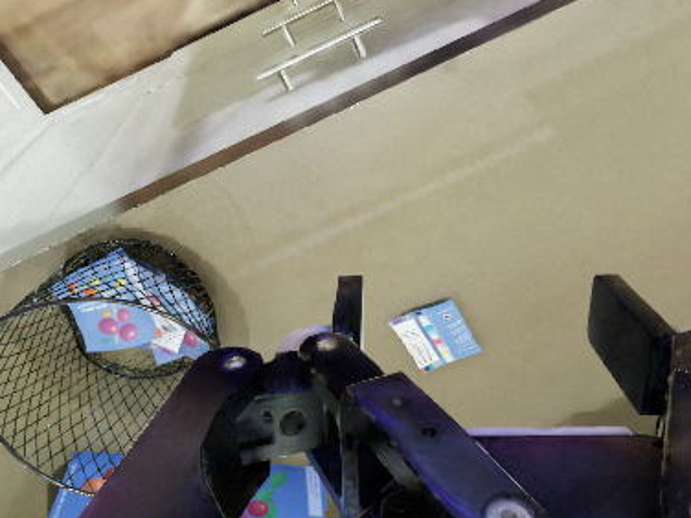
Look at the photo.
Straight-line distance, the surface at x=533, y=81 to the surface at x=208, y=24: 98.8 cm.
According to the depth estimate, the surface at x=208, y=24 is 122.4 cm from the camera.
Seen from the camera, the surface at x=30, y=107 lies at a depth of 114.3 cm.
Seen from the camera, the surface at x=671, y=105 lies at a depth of 44.7 cm.
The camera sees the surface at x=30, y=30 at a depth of 120.2 cm.
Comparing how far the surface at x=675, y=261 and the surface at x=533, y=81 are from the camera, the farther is the surface at x=675, y=261.
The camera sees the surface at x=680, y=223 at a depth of 51.5 cm.
